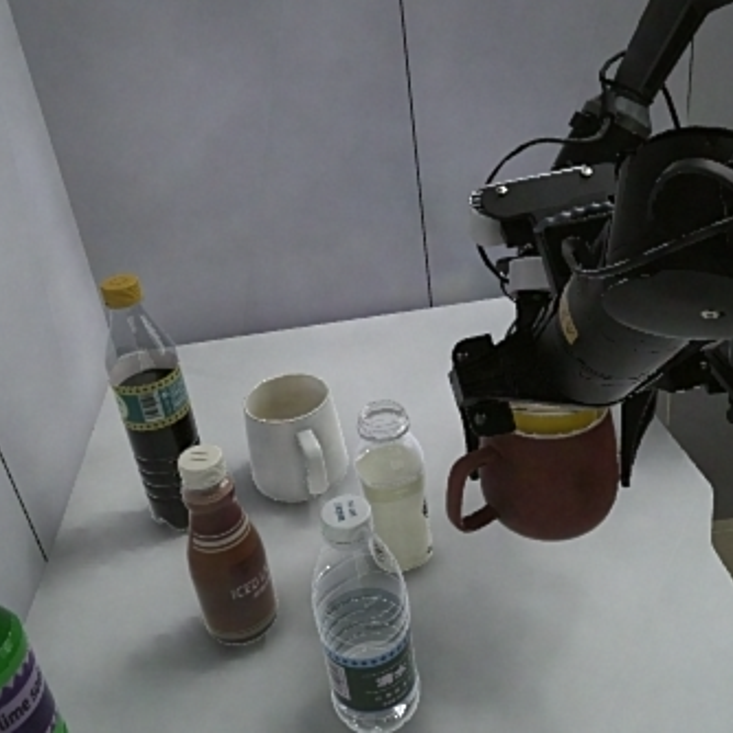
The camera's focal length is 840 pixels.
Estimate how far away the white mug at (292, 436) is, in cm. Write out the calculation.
Physical span ≈ 12.3 cm
Opposite edges: (277, 375), (308, 499)
Span in pixels = √((308 - 277)² + (499 - 375)²) = 128 px
Depth = focal length · physical span / span in pixels = 840 · 12.3 / 128 = 80.7 cm
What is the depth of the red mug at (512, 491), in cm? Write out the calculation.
Physical span ≈ 11.3 cm
Opposite edges: (445, 507), (618, 467)
Span in pixels = √((618 - 445)² + (507 - 467)²) = 178 px
Depth = focal length · physical span / span in pixels = 840 · 11.3 / 178 = 53.3 cm
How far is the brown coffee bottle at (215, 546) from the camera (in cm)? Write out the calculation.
Physical span ≈ 5.3 cm
Opposite edges: (187, 555), (258, 533)
Span in pixels = √((258 - 187)² + (555 - 533)²) = 74 px
Depth = focal length · physical span / span in pixels = 840 · 5.3 / 74 = 60.2 cm
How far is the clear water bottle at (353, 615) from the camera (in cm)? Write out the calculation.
Physical span ≈ 5.8 cm
Opposite edges: (316, 620), (408, 608)
Span in pixels = √((408 - 316)² + (620 - 608)²) = 93 px
Depth = focal length · physical span / span in pixels = 840 · 5.8 / 93 = 52.4 cm
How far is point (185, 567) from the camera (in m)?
0.728
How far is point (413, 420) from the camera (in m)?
0.879
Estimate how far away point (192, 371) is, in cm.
102.3
